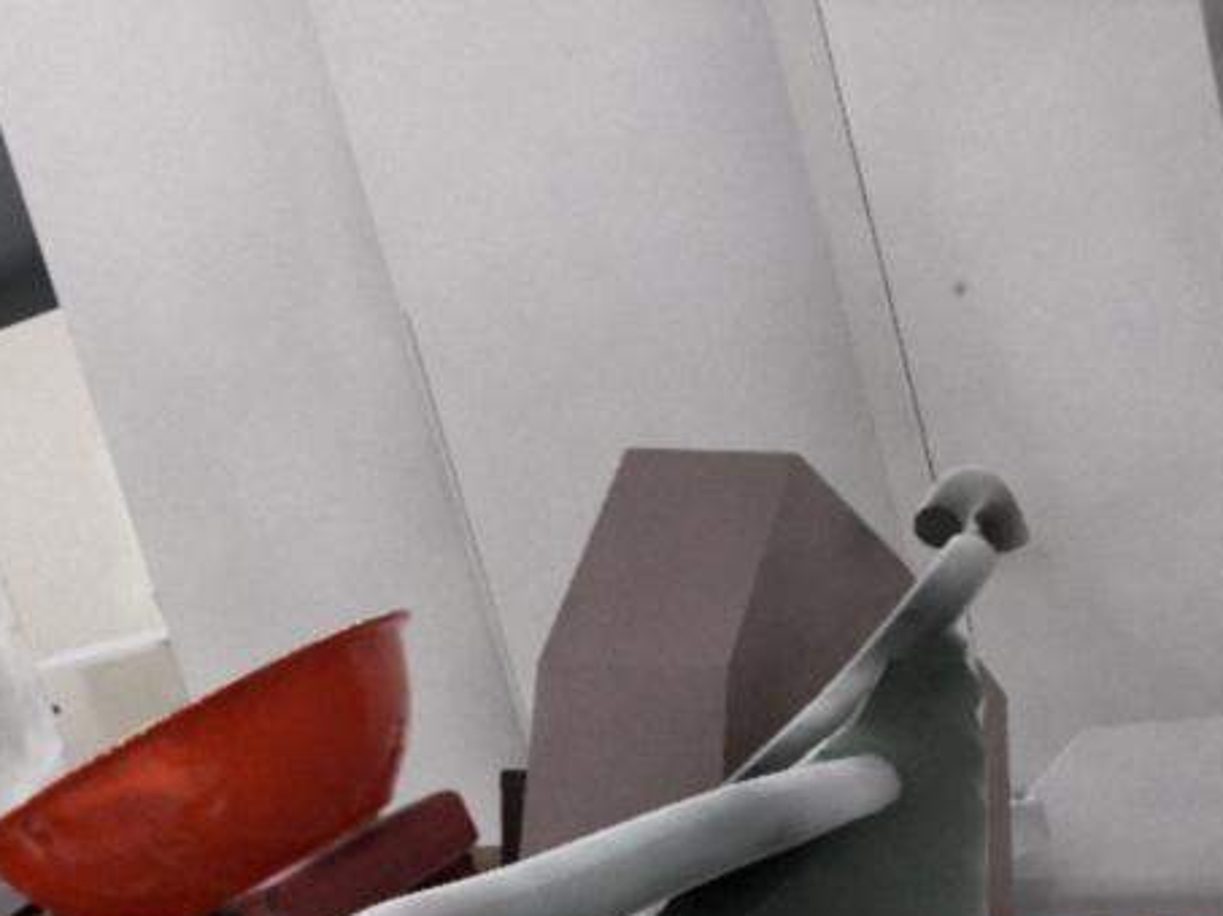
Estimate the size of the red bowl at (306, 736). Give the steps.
Physical size ≈ 12.8 cm
Edges: (32, 903), (412, 686)
Apparent size = sqrt((412 - 32)^2 + (903 - 686)^2) = 438 px
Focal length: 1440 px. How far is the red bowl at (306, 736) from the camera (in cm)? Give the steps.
Depth = focal length * physical size / apparent size = 1440 * 12.8 / 438 = 42.1 cm
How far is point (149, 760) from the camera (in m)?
0.391
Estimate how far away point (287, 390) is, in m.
1.482
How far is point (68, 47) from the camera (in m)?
1.512
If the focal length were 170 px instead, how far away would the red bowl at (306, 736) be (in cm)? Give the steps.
Depth = focal length * physical size / apparent size = 170 * 12.8 / 438 = 5.0 cm
